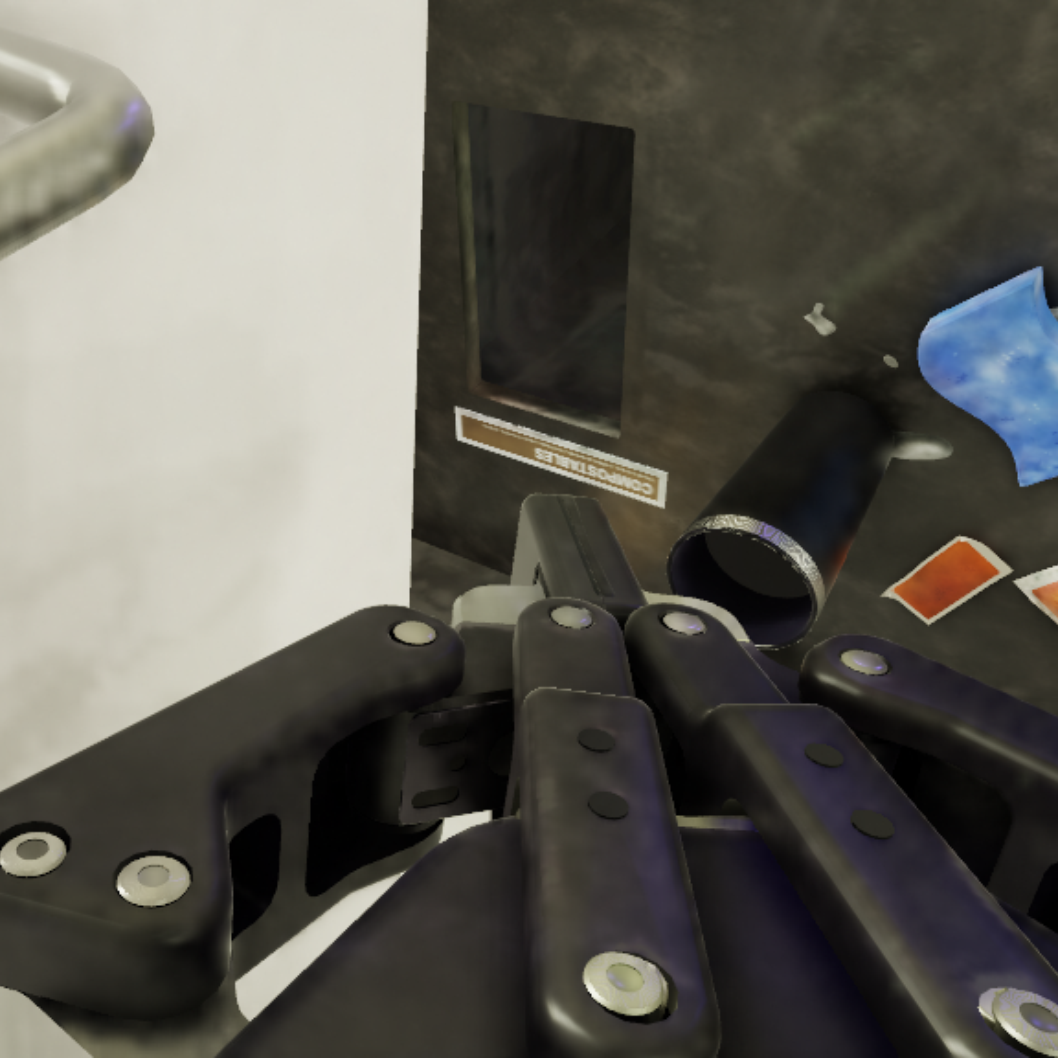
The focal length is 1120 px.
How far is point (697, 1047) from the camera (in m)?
0.068
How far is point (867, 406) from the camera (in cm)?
69.0
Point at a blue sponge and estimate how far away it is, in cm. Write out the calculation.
Pixel: (1014, 392)
Opposite edges: (972, 297), (1048, 478)
Apparent span = √((1048 - 972)² + (478 - 297)²) = 196 px
Physical span ≈ 11.5 cm
Distance = focal length × physical span / apparent span = 1120 × 11.5 / 196 = 65.7 cm
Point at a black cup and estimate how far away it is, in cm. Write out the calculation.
Pixel: (820, 445)
Opposite edges: (733, 474), (850, 549)
Apparent span = √((850 - 733)² + (549 - 474)²) = 139 px
Physical span ≈ 7.6 cm
Distance = focal length × physical span / apparent span = 1120 × 7.6 / 139 = 61.2 cm
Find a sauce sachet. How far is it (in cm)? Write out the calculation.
Pixel: (963, 570)
Opposite edges: (930, 556), (961, 603)
Apparent span = √((961 - 930)² + (603 - 556)²) = 56 px
Physical span ≈ 3.8 cm
Distance = focal length × physical span / apparent span = 1120 × 3.8 / 56 = 76.0 cm
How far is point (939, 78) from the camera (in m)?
0.566
